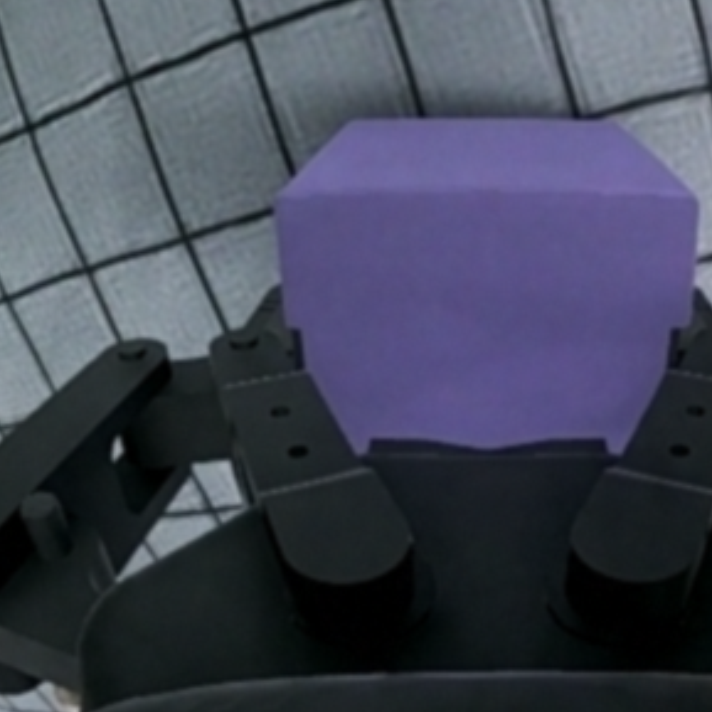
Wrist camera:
Prompt: What's the camera's distance to point (x=237, y=390)? Report lengths in cm. Answer in JSON.
Response: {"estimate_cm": 9.4}

Prompt: For this image, is the camera closer to point (x=434, y=28) or not, when compared with point (x=489, y=560)? Answer in JSON.
Response: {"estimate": false}

Prompt: If I'm looking through this camera, how far away is point (x=429, y=530)? Report lengths in cm. Answer in JSON.
Response: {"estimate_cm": 7.6}

